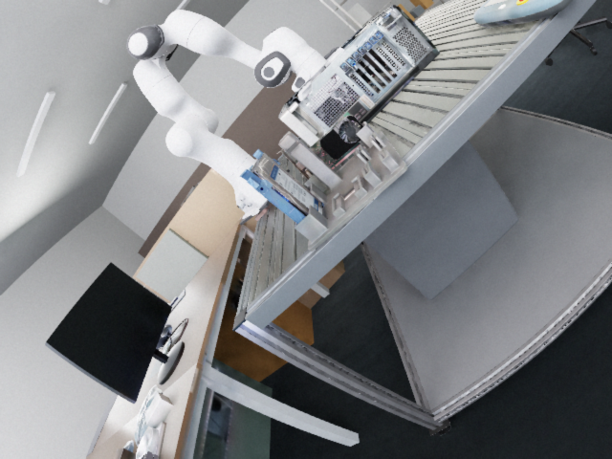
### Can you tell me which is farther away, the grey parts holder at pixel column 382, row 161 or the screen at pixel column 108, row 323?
the screen

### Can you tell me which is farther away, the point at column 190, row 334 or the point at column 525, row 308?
the point at column 190, row 334

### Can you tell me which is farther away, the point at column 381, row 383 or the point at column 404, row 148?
the point at column 381, row 383

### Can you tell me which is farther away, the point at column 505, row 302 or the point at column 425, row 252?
the point at column 425, row 252

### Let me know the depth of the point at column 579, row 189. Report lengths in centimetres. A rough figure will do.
about 82 centimetres

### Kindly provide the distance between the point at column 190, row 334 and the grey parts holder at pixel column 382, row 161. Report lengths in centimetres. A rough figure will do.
about 98 centimetres

